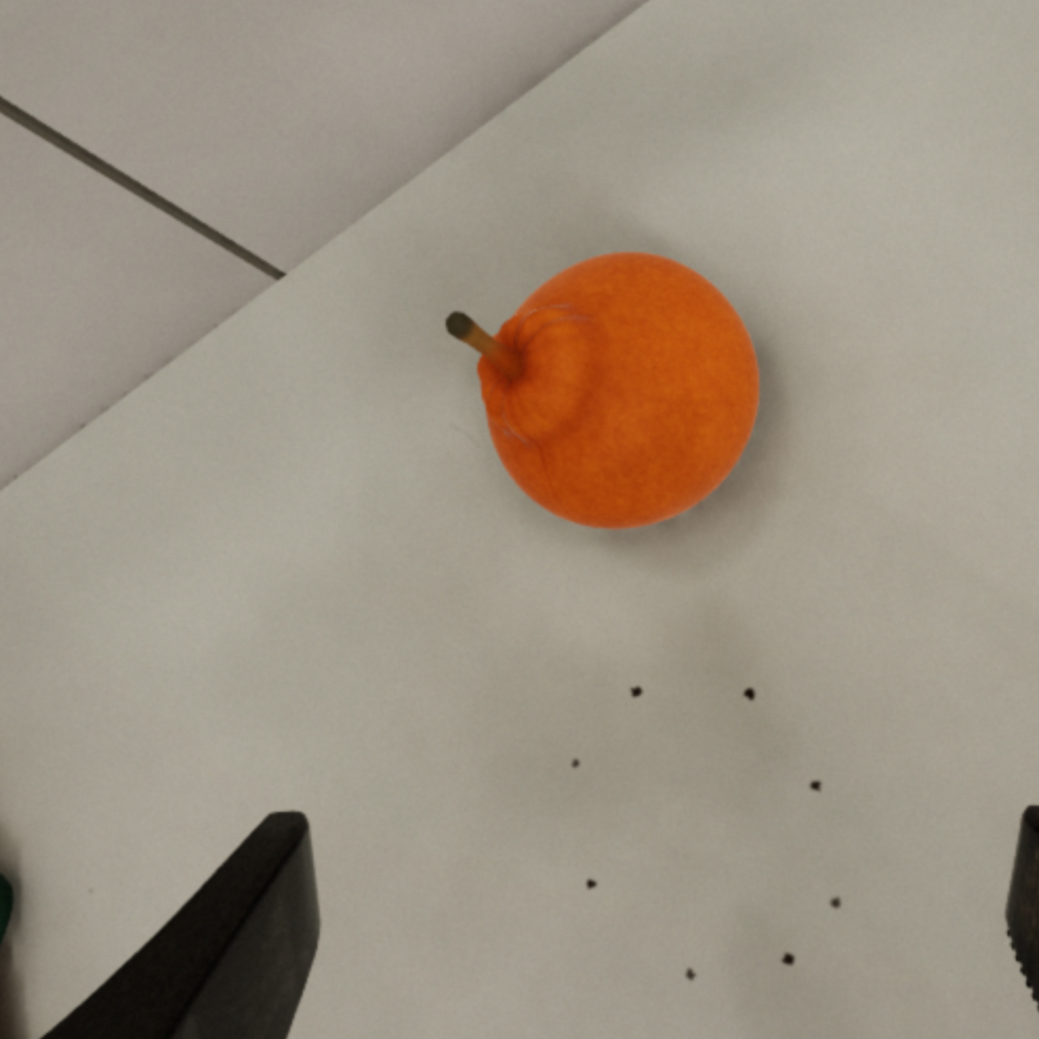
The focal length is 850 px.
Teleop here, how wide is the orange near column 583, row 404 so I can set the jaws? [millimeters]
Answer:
About 81 mm
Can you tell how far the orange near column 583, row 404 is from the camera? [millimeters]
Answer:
About 219 mm
